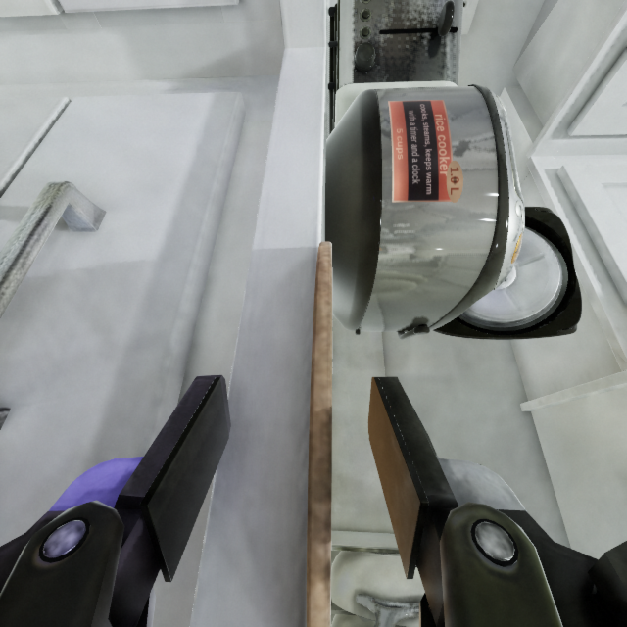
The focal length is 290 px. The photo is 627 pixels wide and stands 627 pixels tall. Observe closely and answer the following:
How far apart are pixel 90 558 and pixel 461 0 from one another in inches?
24.90

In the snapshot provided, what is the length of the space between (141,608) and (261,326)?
0.316 ft

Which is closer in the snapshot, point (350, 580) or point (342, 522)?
point (350, 580)

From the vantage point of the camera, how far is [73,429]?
13.6cm

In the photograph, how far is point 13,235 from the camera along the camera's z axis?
0.15 m

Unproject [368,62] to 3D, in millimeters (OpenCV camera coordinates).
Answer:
(75, -342, 398)

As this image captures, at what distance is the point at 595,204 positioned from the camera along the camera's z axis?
60.4cm

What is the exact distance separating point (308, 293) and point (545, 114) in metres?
0.90

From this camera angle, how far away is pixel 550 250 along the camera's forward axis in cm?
48.0

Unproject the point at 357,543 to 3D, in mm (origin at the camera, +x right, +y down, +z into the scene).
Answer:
(73, 384, 488)

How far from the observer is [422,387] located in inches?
30.26

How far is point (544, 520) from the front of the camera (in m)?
0.63

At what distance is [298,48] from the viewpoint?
0.26 metres

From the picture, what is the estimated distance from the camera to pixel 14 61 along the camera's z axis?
0.31 m

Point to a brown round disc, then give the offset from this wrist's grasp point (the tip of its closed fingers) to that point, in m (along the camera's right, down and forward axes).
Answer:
[317,616], offset (0.005, 0.044, -0.022)

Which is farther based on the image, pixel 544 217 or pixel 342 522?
pixel 342 522

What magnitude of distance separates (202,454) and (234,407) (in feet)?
0.17
